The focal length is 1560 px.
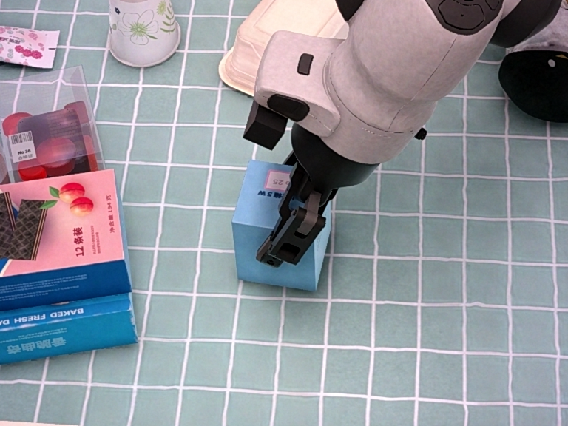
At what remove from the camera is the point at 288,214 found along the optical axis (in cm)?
126.3

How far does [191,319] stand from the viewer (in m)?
1.34

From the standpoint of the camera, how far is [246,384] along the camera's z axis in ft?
4.26

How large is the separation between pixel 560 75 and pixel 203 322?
40.1cm

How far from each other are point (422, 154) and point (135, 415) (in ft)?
1.22

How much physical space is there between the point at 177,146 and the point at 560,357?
0.41m

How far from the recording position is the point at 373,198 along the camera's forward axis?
4.637 ft

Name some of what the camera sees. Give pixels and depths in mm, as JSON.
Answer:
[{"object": "blue cookie box", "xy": [21, 345], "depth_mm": 1299}, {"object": "floral squeeze tube", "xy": [26, 49], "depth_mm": 1524}, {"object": "white paper cup", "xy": [131, 26], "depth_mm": 1487}]

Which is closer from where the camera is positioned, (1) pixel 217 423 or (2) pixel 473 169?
(1) pixel 217 423

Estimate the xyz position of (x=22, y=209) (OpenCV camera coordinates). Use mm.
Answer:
(-217, -3, 1292)

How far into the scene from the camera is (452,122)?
146.6cm

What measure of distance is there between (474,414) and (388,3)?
1.227 ft

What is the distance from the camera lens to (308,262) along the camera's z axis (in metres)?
1.32

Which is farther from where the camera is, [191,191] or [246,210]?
[191,191]

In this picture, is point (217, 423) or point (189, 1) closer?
point (217, 423)

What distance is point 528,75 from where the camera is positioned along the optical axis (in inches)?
56.29

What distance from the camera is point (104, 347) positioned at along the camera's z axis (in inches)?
52.07

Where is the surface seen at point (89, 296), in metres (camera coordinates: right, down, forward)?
(-0.161, 0.070, 1.291)
